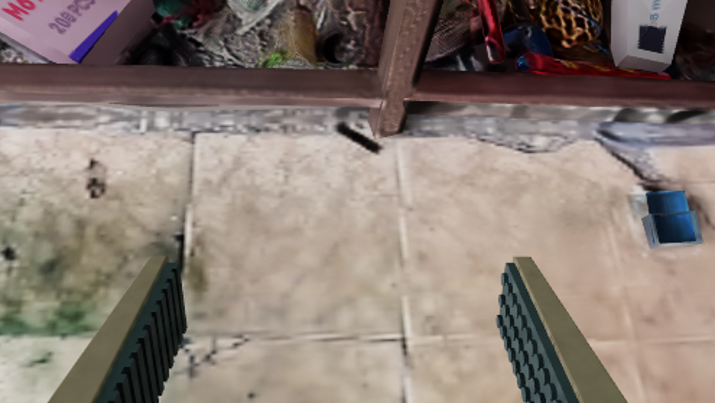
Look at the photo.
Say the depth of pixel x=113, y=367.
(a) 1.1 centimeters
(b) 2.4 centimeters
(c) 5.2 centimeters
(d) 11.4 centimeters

(d) 11.4 centimeters

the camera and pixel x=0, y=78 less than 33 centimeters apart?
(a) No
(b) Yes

(a) No

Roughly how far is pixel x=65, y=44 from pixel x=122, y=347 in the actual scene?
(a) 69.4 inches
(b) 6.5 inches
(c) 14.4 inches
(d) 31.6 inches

(d) 31.6 inches

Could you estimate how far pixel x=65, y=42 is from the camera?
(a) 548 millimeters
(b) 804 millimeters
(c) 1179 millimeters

(b) 804 millimeters

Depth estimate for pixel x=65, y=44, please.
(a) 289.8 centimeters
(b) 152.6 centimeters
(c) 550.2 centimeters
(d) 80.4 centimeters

(d) 80.4 centimeters

